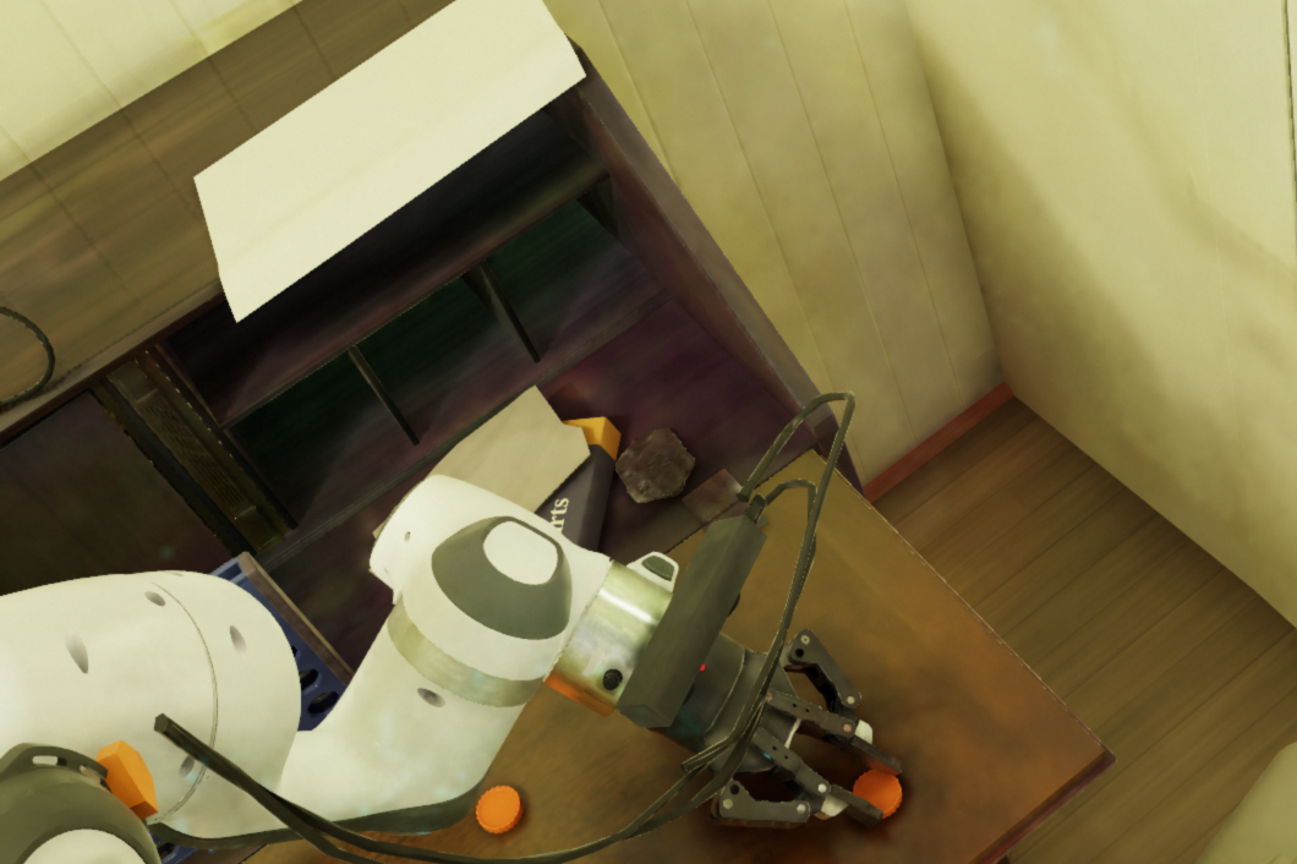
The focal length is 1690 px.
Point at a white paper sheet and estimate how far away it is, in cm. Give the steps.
Pixel: (379, 143)
Opposite edges: (214, 250), (554, 20)
Size in the image = √((554 − 214)² + (250 − 20)²) = 410 px
Physical size ≈ 30.5 cm
Depth = focal length × physical size ÷ size in the image = 1690 × 30.5 ÷ 410 = 125.7 cm
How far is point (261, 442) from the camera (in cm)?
144.3
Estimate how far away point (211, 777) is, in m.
0.737
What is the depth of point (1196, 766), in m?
1.897
